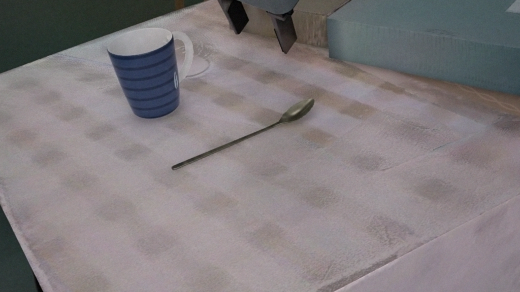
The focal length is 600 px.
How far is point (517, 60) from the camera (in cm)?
65.0
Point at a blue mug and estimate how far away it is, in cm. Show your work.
Pixel: (136, 68)
Endpoints: (142, 28), (174, 110)
Size in the image = sqrt((174 - 142)^2 + (110 - 28)^2) = 88 px
Physical size ≈ 10.9 cm
Depth = focal length * physical size / size in the image = 600 * 10.9 / 88 = 74.3 cm
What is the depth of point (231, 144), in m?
0.658
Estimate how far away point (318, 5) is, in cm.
83.9
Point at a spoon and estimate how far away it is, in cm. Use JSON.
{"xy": [306, 104], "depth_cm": 69.5}
